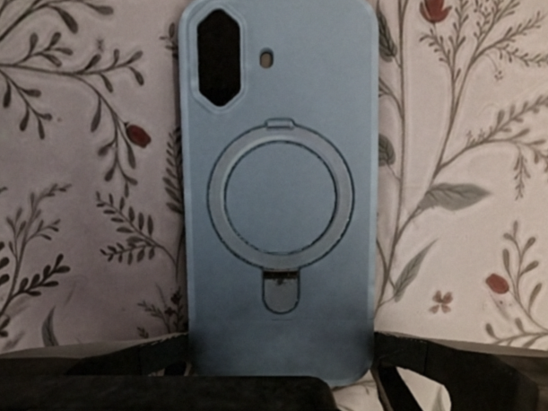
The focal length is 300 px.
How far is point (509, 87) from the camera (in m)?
0.125
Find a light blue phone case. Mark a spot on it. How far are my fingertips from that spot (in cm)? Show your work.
Where the fingertips would meet: pixel (280, 347), depth ≈ 13.1 cm
Light blue phone case: pixel (246, 215), depth ≈ 11.7 cm
Ahead = object depth - fingertip depth = 11.7 - 13.1 = -1.4 cm
Right of the fingertips ≈ -1.4 cm
Down from the fingertips ≈ -5.5 cm
Straight-line distance = √(ahead² + right² + down²) = √((-1.4)² + (-1.4)² + (-5.5)²) = 5.8 cm
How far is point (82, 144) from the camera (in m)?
0.129
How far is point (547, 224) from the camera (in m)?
0.131
